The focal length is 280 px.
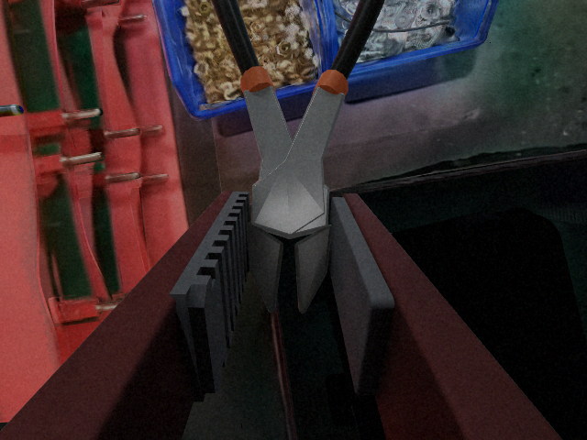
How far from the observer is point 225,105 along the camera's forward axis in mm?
233

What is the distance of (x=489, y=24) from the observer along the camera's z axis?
20.7cm

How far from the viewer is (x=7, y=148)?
0.161 meters

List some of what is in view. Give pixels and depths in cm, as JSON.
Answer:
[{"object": "pinkish-red flat sheet", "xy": [34, 124], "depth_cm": 19.7}]

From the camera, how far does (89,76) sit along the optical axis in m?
0.233

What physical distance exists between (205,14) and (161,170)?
0.139 metres

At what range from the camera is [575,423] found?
0.657 metres

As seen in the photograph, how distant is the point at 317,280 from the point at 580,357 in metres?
0.922

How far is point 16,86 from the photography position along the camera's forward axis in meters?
0.159

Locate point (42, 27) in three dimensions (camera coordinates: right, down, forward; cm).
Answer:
(-17.1, -13.1, 19.4)

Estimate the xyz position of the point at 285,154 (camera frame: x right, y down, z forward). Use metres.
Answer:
(-0.002, -0.017, 0.073)

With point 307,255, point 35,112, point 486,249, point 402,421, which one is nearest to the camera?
point 402,421

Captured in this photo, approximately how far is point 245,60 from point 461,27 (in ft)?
0.790

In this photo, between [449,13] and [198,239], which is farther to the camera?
[449,13]

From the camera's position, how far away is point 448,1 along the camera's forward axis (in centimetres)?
22.9

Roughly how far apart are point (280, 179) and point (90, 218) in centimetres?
23.5

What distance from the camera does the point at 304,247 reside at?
7.0 cm

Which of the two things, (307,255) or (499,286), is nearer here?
(307,255)
